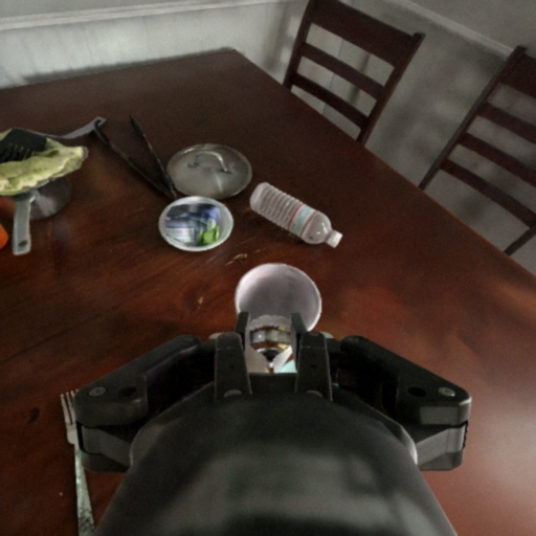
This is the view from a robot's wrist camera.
### Before the grasp: does the small packs fit within a 4.1 centimeters grip aperture?
No.

### Quick check: how far is the steel pot at [49, 196] from the chair at [321, 15] (cm)?
100.9

### what depth is the chair at [321, 15] at
Use cm.
102.3

### Which has the larger depth value, the small packs or the silver pot lid at [210, 163]?
silver pot lid

